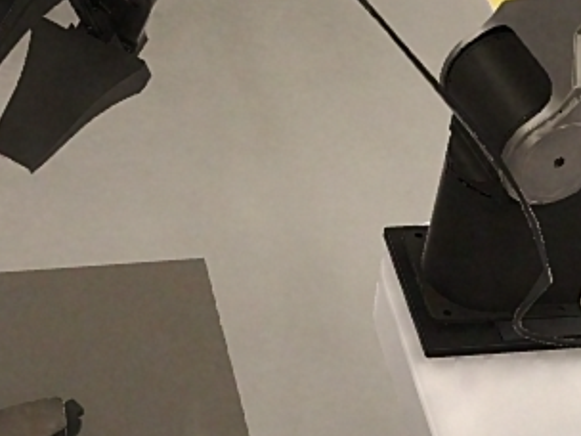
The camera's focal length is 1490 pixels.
Input: Quick sanity check: point x=490, y=132 more than 4 feet out from the camera? Reply YES or NO.
Output: NO
Input: Say the depth of point x=211, y=190. A rough figure will do. Tell me briefly.
Output: Its depth is about 7 feet.
Input: i need the depth for point x=341, y=54
A rough figure will do. Tell me briefly.
Output: Around 8 feet.
Input: Does point x=10, y=165 sit beyond the 4 feet mark from the camera? Reply YES or NO.
Output: YES
Input: closest to cam between point x=318, y=291 and point x=572, y=352? Tell me briefly.
Output: Point x=572, y=352, by the look of it.
Input: i need the depth for point x=90, y=249
A rough figure will do. Tell me briefly.
Output: 7 feet from the camera.
